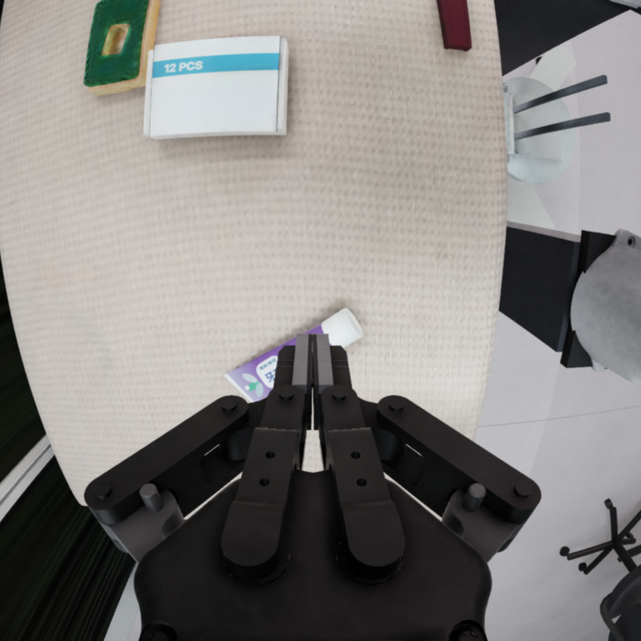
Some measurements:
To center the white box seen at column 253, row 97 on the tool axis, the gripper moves 2.1 inches to the left and 4.7 inches up.
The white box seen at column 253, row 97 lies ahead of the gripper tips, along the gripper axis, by 9.1 inches.
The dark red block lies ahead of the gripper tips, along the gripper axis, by 10.6 inches.
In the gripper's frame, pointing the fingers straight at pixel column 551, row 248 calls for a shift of 12.2 inches to the right and 1.3 inches down.
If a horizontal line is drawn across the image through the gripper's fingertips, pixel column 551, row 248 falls above it.
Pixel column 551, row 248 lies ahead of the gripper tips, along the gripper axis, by 11.3 inches.
